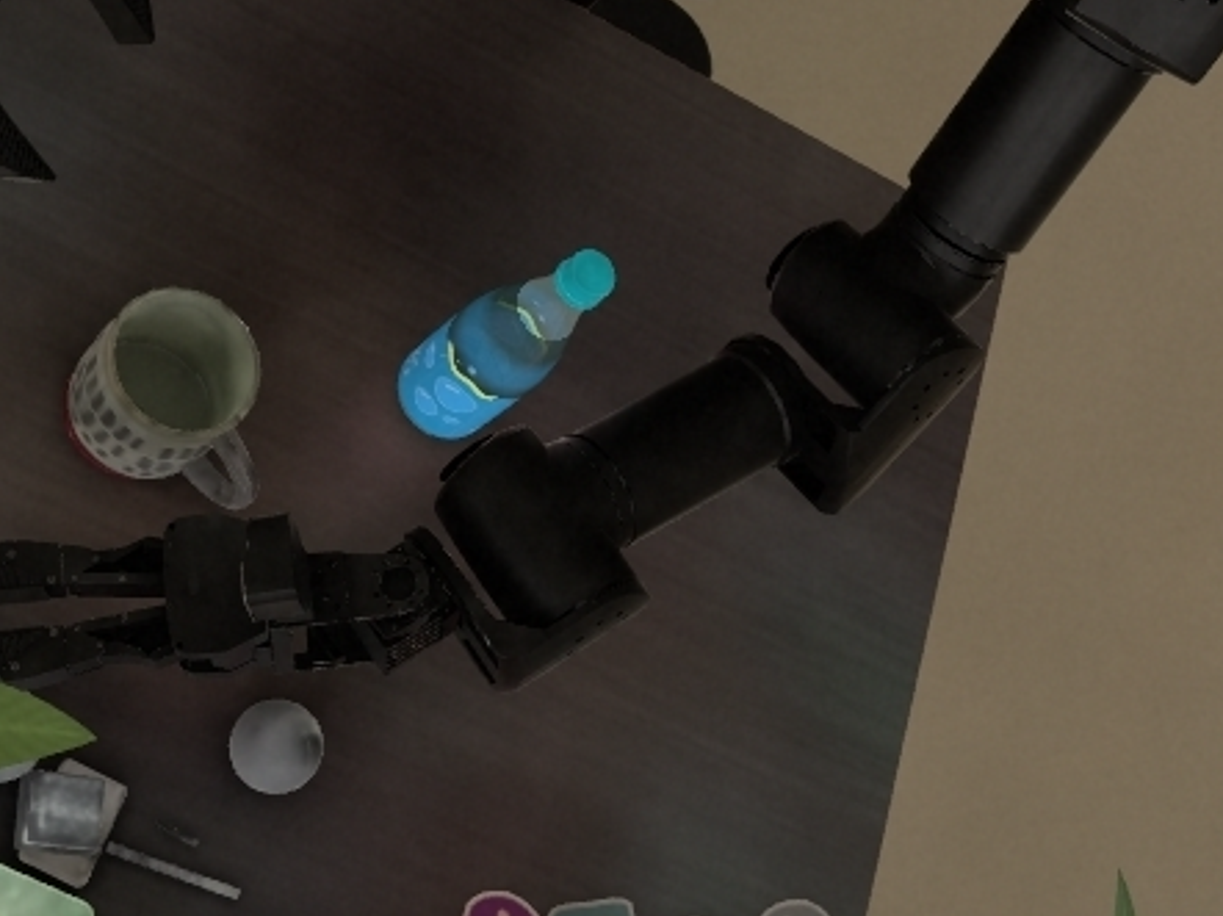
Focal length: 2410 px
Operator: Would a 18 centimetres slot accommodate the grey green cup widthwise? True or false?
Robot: true
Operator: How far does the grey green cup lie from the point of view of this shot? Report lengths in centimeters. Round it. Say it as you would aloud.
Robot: one hundred fifty-four centimetres
